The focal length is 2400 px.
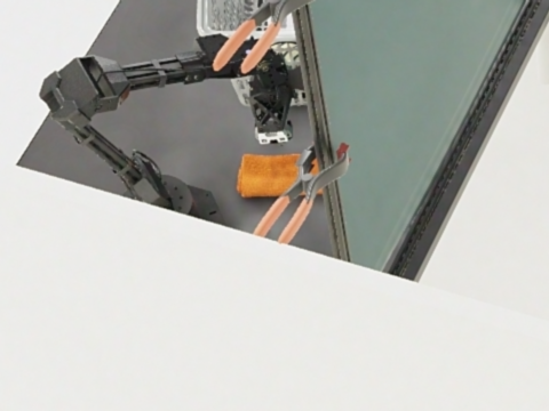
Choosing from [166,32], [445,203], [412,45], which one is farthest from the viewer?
[166,32]

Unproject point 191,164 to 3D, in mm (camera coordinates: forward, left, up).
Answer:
(4167, 144, 70)

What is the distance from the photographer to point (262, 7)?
306.4 centimetres

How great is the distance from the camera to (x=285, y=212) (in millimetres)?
4078

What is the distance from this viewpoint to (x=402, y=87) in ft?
12.133

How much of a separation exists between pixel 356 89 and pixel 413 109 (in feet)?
0.972

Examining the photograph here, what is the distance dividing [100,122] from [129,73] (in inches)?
20.79

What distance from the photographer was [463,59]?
12.979 ft

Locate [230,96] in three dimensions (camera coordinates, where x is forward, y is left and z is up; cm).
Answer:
(425.1, 7.8, 19.3)

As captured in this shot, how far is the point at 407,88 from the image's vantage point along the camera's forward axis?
3726 millimetres

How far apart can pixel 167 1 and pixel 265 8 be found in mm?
1363

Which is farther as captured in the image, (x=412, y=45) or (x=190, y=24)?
(x=190, y=24)

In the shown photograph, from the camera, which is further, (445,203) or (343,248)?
(445,203)

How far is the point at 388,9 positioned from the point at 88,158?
855mm

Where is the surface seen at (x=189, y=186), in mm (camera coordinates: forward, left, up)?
(4098, 145, 32)

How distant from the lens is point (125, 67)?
374.1cm

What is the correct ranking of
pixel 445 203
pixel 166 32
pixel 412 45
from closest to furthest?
pixel 412 45, pixel 445 203, pixel 166 32

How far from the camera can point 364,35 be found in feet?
11.392

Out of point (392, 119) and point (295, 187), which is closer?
point (295, 187)

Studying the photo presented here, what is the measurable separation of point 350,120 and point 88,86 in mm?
434

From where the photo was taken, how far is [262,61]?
3.816 m

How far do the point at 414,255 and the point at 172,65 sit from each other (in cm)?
54.5

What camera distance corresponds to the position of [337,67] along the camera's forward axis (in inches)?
134.02
